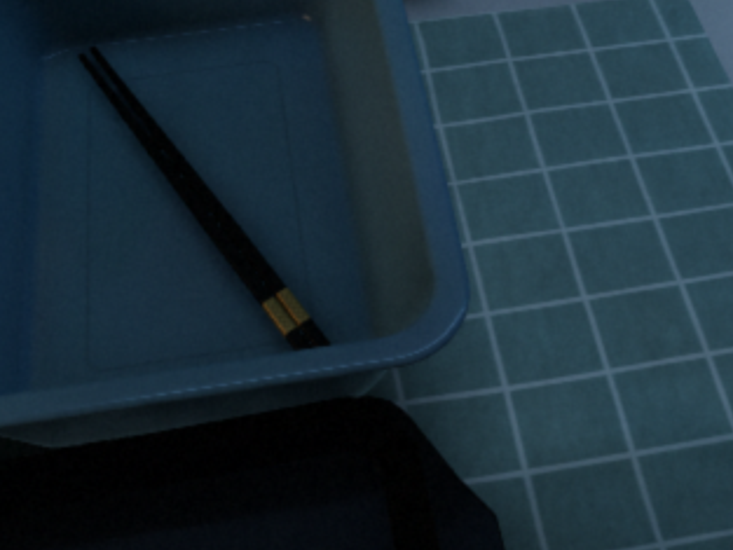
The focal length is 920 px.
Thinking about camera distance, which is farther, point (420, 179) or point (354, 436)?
point (354, 436)

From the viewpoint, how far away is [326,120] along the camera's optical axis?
1.631ft

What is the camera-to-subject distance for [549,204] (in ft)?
1.540

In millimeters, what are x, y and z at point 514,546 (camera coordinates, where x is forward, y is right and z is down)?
(381, 61, 113)

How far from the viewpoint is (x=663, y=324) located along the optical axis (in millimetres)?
431

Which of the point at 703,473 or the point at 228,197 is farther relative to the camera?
the point at 228,197

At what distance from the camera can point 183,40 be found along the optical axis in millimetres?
532

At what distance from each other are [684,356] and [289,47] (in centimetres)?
27.6

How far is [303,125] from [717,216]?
222mm

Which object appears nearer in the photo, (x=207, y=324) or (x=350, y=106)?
(x=207, y=324)

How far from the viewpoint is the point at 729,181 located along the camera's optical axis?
473mm

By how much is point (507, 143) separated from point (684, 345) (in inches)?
5.64

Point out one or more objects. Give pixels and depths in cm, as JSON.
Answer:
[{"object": "black chopsticks", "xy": [176, 183], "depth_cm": 47.0}, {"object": "blue bin", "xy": [85, 291], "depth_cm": 44.8}]

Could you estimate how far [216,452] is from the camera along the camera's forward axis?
0.395 m

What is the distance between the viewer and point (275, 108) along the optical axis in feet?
1.650

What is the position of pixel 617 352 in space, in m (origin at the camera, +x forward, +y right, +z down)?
(0.425, 0.117, 0.036)

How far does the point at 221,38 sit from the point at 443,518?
1.021 ft

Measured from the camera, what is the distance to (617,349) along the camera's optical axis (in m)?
0.425
